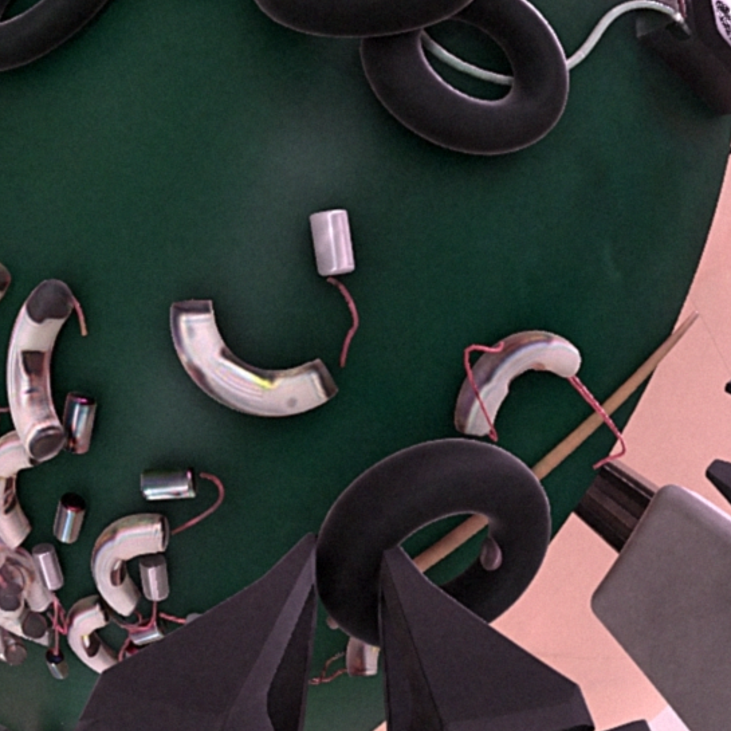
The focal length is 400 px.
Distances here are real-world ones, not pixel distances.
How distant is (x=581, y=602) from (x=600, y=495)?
53.88 inches

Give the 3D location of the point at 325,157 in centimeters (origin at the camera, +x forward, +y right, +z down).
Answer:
(11.7, -1.2, -6.7)

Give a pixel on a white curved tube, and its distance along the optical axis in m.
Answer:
(543, 354), 0.132 m

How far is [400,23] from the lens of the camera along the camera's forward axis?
8.2 cm

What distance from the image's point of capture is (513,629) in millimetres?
1297

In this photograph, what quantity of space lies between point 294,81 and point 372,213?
0.054 metres

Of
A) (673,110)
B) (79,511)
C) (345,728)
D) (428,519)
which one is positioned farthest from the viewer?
(345,728)

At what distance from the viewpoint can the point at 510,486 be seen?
0.092m

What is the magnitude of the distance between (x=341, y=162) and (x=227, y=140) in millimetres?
37

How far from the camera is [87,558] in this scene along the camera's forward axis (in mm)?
126

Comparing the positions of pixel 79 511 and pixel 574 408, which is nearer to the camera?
pixel 79 511

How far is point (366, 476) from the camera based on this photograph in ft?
0.313

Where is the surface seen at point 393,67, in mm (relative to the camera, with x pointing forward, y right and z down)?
(95, 9, -88)

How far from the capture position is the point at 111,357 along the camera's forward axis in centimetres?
11.5

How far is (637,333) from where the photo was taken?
0.524 ft

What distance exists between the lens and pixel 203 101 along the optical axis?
103mm

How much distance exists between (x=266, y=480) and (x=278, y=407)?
37 mm

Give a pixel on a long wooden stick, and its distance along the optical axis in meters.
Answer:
(620, 396), 0.159 meters

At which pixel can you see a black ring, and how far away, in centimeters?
(519, 531), 9.8 centimeters

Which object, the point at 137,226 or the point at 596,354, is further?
the point at 596,354
